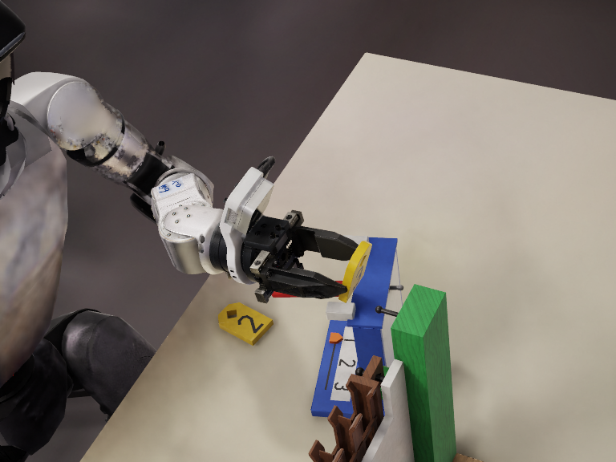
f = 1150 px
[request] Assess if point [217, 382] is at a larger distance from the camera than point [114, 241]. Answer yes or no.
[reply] No
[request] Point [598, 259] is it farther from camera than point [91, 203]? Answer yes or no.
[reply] No
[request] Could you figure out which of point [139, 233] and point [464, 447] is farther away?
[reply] point [139, 233]
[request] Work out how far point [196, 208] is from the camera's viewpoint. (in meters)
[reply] 1.09
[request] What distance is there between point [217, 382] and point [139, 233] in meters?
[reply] 1.33
